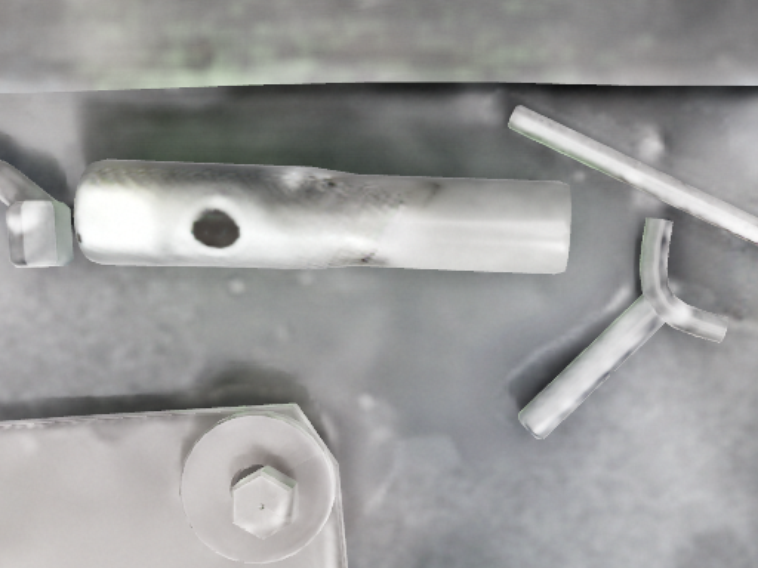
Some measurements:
* **breadth of the spark plug spanner (centimetres):** 2
* **the spark plug spanner max extent (centimetres):** 10
* **range to the forked metal rod (centimetres):** 19
* **the spark plug spanner seen at column 259, row 232–the forked metal rod seen at column 607, row 361 distance (centimetres):** 8
* **the spark plug spanner range from camera (centimetres):** 17
